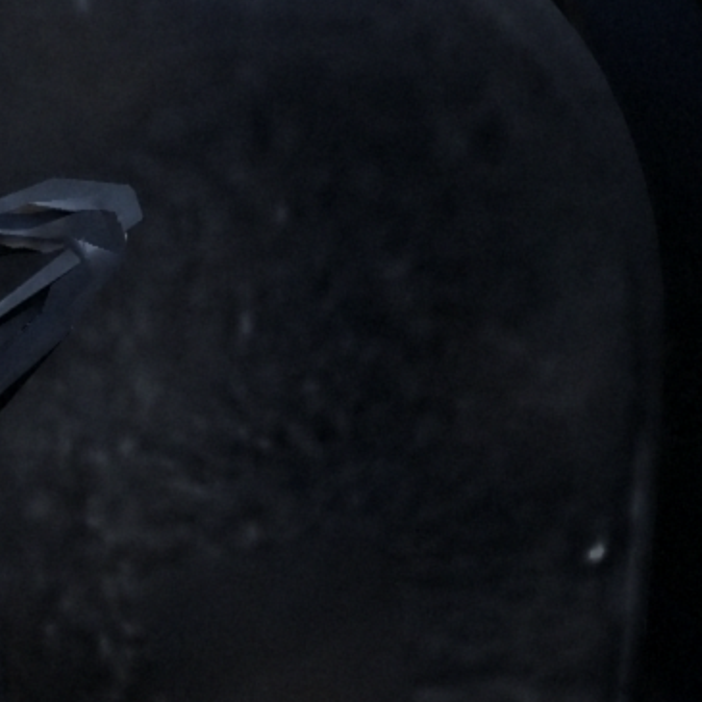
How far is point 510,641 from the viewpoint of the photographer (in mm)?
132

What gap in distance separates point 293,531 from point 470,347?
23 mm

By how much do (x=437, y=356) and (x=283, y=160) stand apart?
0.02 m

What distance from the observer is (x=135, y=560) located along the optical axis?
0.422ft

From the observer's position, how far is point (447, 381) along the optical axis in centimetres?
12.5

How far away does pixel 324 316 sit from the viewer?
0.12 m

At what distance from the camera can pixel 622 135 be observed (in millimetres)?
125

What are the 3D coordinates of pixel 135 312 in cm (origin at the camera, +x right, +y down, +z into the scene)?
(-1.9, -0.3, 12.3)

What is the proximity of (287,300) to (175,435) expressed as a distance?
16 mm

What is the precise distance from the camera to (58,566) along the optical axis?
0.13m

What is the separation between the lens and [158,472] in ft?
0.41

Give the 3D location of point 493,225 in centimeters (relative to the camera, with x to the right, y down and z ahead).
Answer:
(1.2, -1.1, 12.3)

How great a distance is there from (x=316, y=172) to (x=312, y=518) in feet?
0.10

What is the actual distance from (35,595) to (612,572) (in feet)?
0.18

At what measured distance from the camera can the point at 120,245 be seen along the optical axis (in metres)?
0.08

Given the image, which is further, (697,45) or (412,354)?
(697,45)

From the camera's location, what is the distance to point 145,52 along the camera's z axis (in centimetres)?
11.9

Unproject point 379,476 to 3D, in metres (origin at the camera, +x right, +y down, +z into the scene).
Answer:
(0.003, 0.011, 0.126)

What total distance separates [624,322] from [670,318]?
26 millimetres

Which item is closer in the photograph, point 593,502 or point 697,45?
point 593,502

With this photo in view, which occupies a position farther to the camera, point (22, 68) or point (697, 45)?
point (697, 45)
